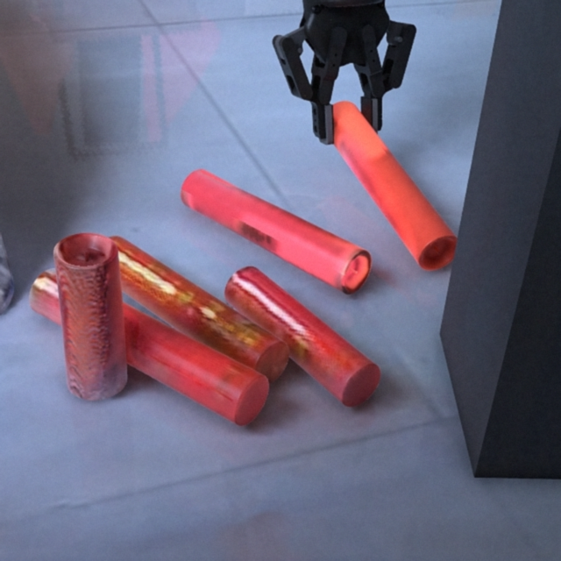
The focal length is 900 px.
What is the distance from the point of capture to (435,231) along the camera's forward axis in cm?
72.3

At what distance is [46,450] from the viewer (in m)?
0.561

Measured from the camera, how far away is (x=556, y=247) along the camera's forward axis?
45.6 cm

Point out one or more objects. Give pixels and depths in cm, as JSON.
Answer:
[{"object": "short red candle", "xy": [345, 359], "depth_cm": 59.3}, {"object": "red candle stub", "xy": [90, 274], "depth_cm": 54.4}]

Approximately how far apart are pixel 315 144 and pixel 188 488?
0.481 metres

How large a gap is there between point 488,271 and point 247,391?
6.55 inches

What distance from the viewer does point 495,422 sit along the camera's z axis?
1.734 ft

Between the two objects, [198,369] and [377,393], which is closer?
[198,369]

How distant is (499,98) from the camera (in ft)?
1.714

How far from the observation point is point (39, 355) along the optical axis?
2.087 feet

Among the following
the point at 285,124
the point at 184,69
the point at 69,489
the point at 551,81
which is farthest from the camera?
the point at 184,69

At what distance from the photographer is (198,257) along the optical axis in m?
0.748

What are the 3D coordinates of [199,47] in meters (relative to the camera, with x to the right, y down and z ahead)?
(-0.103, -0.297, 1.145)

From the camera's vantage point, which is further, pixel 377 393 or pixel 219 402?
pixel 377 393

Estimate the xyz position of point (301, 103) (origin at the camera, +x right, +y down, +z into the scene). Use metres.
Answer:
(0.024, -0.199, 1.014)

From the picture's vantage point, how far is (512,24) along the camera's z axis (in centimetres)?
49.9

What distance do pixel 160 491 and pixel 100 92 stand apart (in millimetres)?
602
